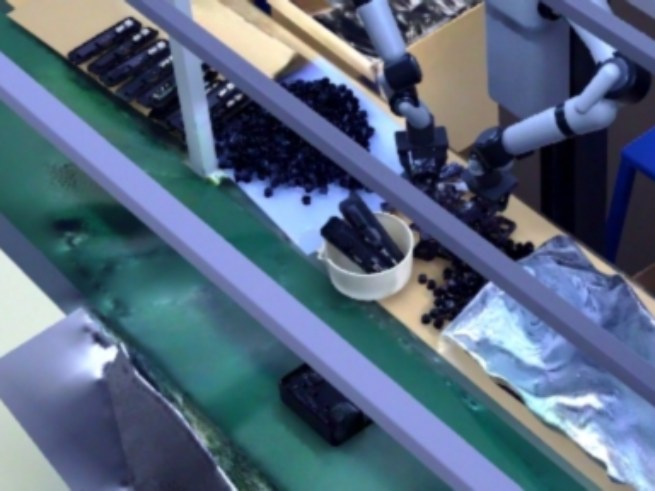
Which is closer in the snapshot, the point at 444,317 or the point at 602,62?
the point at 602,62

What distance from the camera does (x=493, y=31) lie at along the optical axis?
4.317 meters

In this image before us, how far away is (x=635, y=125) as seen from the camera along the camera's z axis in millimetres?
5652

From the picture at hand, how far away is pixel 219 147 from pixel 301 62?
0.326 meters

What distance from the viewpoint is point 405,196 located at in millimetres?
2904

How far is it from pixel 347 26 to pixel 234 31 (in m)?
0.254

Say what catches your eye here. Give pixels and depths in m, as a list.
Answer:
- long black slab [350, 208]: 4.296 m
- post [200, 147]: 4.484 m
- white bowl [364, 288]: 4.227 m
- grey panel [137, 403]: 4.111 m

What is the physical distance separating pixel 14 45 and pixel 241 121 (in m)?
0.609

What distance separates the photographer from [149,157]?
461.1 cm

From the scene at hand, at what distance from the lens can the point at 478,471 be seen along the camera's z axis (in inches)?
109.99

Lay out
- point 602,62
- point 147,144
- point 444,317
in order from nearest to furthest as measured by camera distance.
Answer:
point 602,62, point 444,317, point 147,144

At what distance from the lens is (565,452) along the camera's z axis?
3956 millimetres

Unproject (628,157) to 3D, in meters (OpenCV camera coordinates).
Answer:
(0.682, -0.199, 4.919)

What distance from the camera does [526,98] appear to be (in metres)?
4.347

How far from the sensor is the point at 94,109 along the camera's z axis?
4734 millimetres

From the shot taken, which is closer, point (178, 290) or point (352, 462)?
point (352, 462)

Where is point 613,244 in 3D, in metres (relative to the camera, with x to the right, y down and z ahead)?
(0.674, -0.002, 5.123)

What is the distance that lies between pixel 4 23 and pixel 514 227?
1.355 metres
